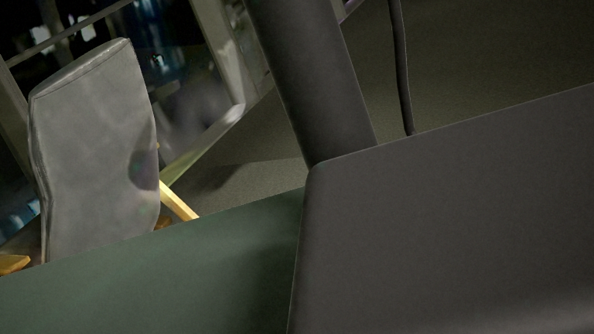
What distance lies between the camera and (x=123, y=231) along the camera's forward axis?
205.1cm

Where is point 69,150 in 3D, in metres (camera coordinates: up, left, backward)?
(0.043, 0.595, -1.747)

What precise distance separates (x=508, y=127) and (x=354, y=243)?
6.7 centimetres

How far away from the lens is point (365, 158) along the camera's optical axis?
8.87 inches

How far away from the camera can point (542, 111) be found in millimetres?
210

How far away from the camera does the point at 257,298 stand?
0.27 metres

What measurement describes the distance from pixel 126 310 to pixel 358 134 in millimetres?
129

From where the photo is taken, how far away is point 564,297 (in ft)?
0.44

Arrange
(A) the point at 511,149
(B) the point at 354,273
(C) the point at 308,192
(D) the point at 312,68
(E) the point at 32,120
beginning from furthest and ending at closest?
(E) the point at 32,120 → (D) the point at 312,68 → (C) the point at 308,192 → (A) the point at 511,149 → (B) the point at 354,273

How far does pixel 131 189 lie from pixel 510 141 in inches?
73.78

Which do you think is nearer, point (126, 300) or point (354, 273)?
point (354, 273)

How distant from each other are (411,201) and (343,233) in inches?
0.85

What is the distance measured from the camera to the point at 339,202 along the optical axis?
20.3 centimetres

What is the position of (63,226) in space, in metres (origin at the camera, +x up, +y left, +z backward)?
(-0.162, 0.640, -1.828)

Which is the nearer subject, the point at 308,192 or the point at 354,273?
the point at 354,273

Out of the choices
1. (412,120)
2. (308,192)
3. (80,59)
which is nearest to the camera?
(308,192)

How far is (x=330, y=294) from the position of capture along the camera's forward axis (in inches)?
6.40

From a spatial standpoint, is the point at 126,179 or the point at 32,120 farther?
the point at 126,179

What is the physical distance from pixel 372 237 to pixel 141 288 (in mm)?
162

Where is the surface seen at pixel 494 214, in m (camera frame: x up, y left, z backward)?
(-0.012, -0.050, -0.169)

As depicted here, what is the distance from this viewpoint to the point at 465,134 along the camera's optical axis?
0.21 metres

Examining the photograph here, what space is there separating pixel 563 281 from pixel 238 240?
0.20 meters

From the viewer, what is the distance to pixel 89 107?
179.3cm
